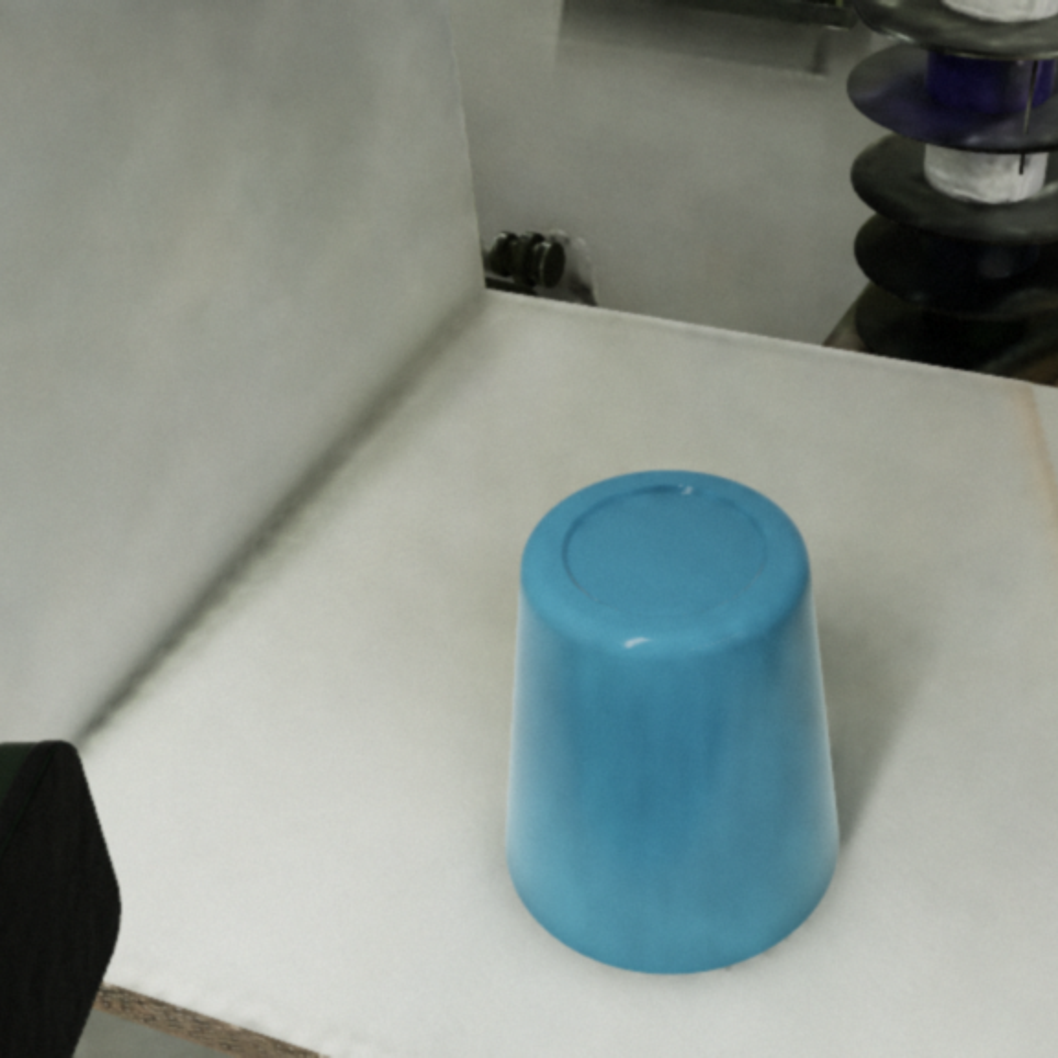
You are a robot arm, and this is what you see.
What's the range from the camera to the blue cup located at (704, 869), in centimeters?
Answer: ~29.3 cm.
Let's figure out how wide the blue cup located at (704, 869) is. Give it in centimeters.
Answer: ~6.4 cm.
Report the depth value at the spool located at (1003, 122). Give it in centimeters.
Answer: ~105.6 cm.
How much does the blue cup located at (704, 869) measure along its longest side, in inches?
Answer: ~4.1 in.
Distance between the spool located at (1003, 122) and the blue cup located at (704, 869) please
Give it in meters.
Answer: ~0.877 m.
